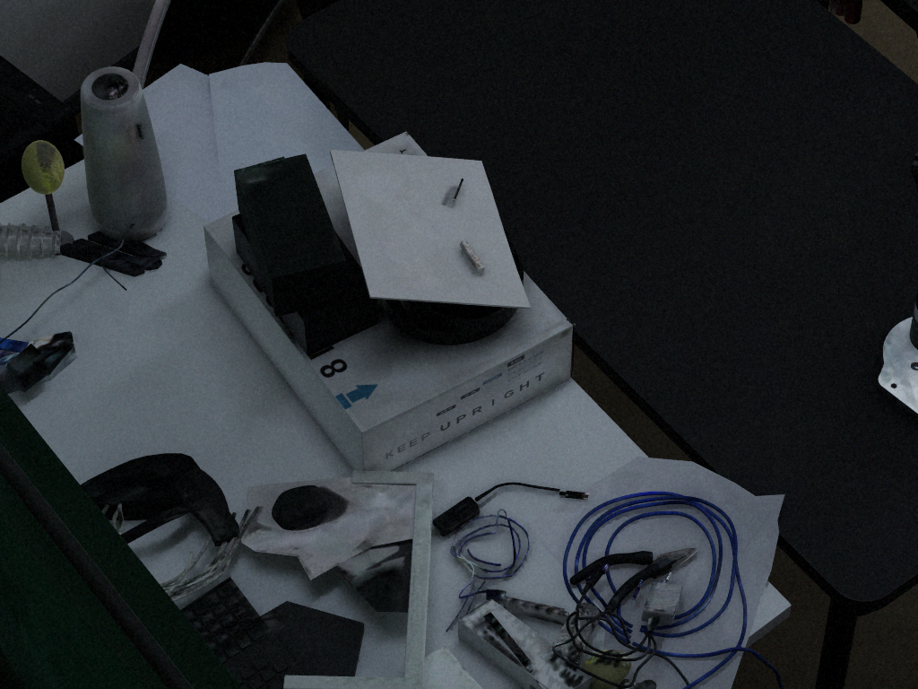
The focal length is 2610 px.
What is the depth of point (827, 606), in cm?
414.1
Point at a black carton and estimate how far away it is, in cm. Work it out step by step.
Position in the image: (312, 267)
Edge pixels: (266, 161), (317, 306)
Size in pixels = sqrt((317 - 266)^2 + (306 - 161)^2) = 154 px
Physical size ≈ 21.2 cm
Depth = focal length * physical size / size in pixels = 2610 * 21.2 / 154 = 359.3 cm
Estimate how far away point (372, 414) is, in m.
3.363
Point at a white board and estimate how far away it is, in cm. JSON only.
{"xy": [407, 234], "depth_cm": 341.6}
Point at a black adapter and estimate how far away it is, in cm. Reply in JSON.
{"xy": [460, 511], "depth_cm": 337.8}
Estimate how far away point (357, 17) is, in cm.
394.3
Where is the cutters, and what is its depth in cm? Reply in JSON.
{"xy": [673, 560], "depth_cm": 334.5}
